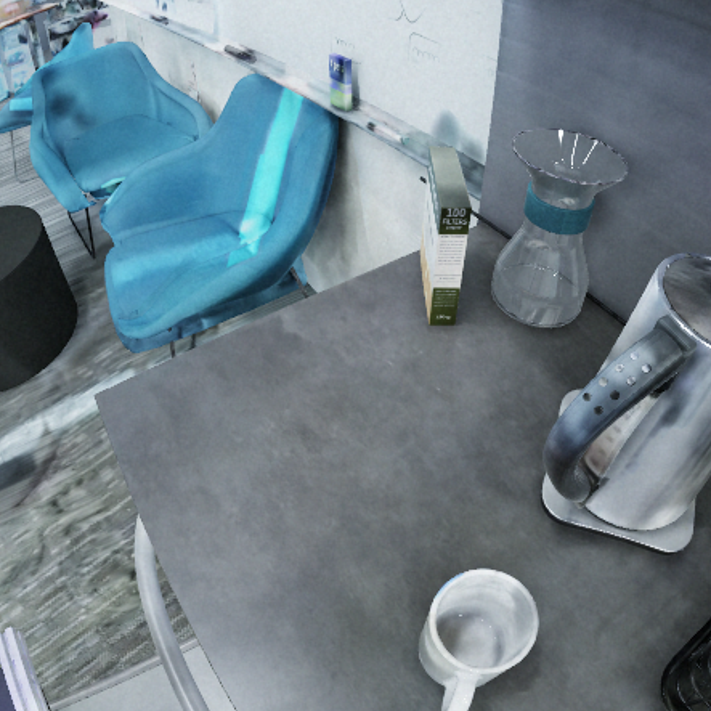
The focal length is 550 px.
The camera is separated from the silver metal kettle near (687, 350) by 31.5 cm.
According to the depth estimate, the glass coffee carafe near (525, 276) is 61.9 cm from the camera.
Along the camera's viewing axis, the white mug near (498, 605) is 38.5 cm out.
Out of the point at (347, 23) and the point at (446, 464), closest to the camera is the point at (446, 464).
